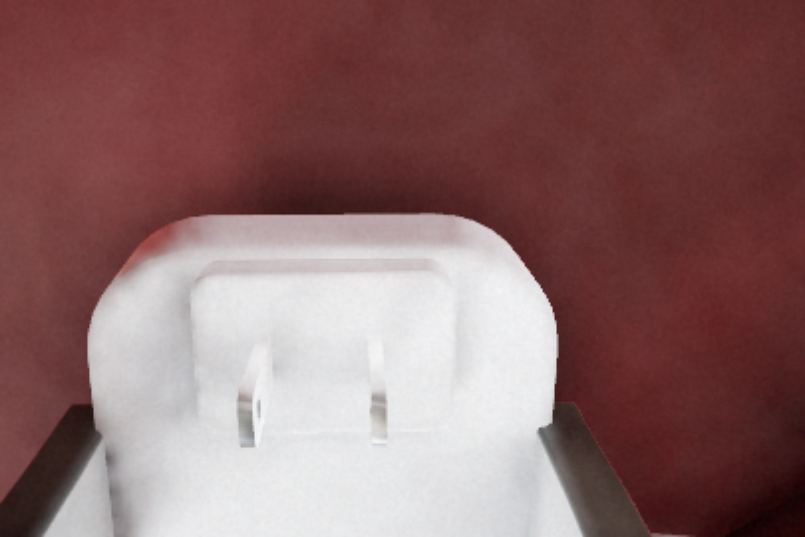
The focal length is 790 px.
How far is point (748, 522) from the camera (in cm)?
14.6
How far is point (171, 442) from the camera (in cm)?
10.1
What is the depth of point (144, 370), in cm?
9.8
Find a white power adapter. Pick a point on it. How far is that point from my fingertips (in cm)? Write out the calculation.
Where the fingertips would meet: at (327, 450), depth ≈ 11.7 cm
White power adapter: at (227, 364), depth ≈ 9.2 cm
Ahead = object depth − fingertip depth = 9.2 − 11.7 = -2.5 cm
Right of the fingertips ≈ -1.1 cm
Down from the fingertips ≈ -1.6 cm
Distance = √(ahead² + right² + down²) = √((-2.5)² + (-1.1)² + (-1.6)²) = 3.2 cm
